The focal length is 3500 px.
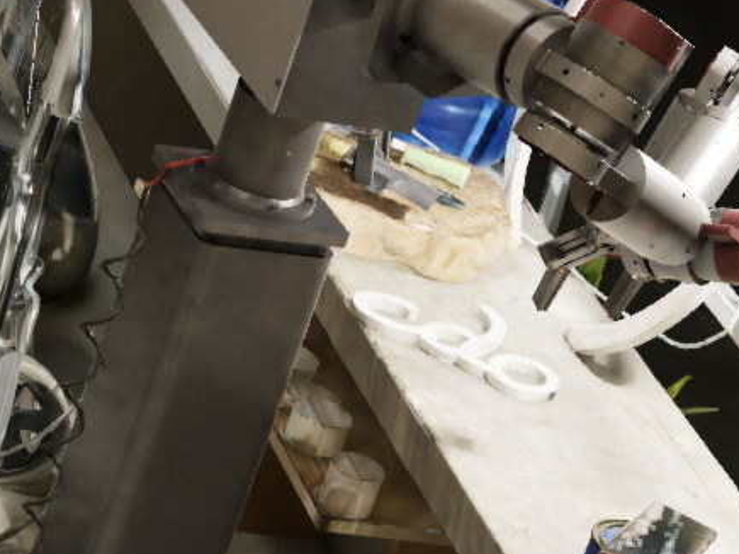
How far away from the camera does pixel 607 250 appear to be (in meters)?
3.783

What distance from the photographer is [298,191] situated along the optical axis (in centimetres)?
363.0

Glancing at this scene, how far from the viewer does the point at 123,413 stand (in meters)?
3.691

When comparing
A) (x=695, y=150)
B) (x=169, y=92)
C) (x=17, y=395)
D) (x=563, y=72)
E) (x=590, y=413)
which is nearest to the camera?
(x=563, y=72)

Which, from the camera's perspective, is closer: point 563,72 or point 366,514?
point 563,72

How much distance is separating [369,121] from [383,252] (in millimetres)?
836

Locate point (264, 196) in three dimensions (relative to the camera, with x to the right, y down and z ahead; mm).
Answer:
(-109, -83, 3606)

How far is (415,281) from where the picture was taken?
4336 mm

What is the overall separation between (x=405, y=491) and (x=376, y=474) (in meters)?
0.117

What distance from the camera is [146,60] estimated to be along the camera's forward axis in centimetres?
571.8

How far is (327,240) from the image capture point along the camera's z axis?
3621 mm

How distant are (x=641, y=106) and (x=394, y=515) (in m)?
1.113

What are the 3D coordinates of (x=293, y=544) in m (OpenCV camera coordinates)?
(-0.105, 0.366, 4.790)

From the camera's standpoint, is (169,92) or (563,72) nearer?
(563,72)

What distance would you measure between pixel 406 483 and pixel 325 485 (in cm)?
16.1

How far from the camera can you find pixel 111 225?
18.182 feet

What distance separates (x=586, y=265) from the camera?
4.973m
